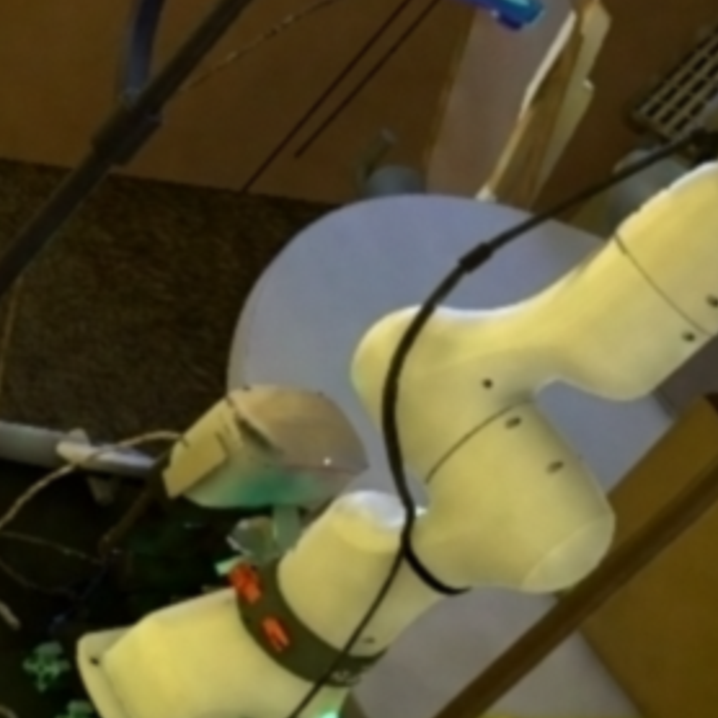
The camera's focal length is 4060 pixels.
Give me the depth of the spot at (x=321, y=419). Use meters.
The camera is separated from the spot at (x=321, y=419) by 3.40 metres.
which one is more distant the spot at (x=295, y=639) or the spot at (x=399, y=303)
Comparing the spot at (x=295, y=639) with the spot at (x=399, y=303), the object at greater depth is the spot at (x=399, y=303).
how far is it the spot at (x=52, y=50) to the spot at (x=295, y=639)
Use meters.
The segment joining the spot at (x=52, y=50) and the spot at (x=295, y=639) has a length of 2.14 metres.
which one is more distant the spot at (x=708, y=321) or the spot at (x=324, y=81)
Between the spot at (x=708, y=321) and the spot at (x=324, y=81), the more distant from the lens is the spot at (x=324, y=81).
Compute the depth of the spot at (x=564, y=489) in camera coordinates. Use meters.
The range from the camera to the spot at (x=564, y=489) is 3.11 metres.
